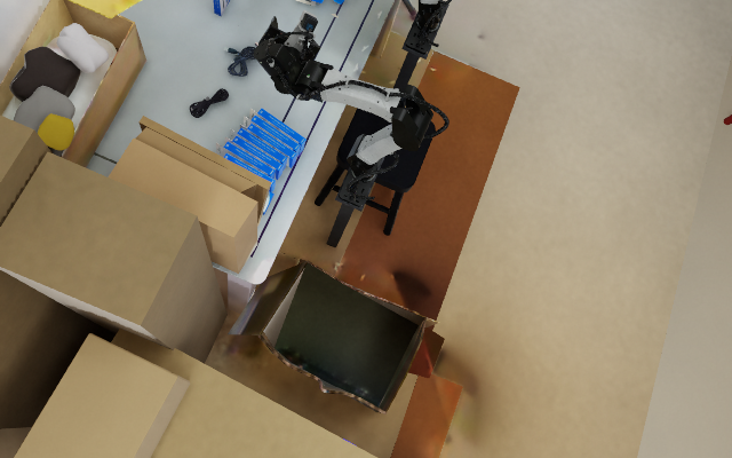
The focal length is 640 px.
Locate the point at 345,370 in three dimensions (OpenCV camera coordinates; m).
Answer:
(-0.074, 0.526, 2.381)

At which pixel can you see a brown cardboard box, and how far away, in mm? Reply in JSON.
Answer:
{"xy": [152, 134], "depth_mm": 1375}

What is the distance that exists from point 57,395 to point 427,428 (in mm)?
1456

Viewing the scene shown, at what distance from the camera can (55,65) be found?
5.110 ft

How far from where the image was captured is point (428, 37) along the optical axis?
1.937 metres

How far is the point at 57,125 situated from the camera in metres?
1.485

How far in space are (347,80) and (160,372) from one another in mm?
723

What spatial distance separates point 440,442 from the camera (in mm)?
2369

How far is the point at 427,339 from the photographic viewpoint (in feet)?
8.087

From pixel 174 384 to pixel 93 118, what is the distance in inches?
28.81

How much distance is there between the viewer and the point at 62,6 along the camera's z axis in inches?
65.52

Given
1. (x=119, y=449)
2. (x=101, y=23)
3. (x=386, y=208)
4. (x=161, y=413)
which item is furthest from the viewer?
(x=386, y=208)

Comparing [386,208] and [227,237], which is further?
[386,208]

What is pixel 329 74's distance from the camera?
141.4 centimetres

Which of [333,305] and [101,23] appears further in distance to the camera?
[333,305]

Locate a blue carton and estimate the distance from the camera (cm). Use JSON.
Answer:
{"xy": [294, 147], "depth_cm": 173.0}

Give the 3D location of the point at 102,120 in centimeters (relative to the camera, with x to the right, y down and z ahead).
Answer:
(-68.7, -28.2, 166.8)

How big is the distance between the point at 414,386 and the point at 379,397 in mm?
143

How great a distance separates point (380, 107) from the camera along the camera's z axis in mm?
1382

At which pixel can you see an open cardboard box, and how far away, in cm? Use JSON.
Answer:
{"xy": [317, 325], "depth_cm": 241.0}
